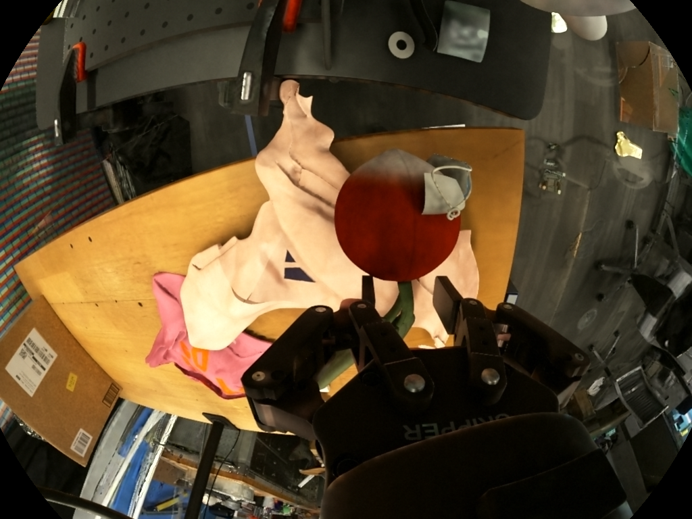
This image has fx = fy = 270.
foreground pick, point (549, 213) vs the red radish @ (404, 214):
red radish @ (404, 214)
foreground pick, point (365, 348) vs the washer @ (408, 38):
point (365, 348)
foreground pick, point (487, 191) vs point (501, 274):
point (487, 191)
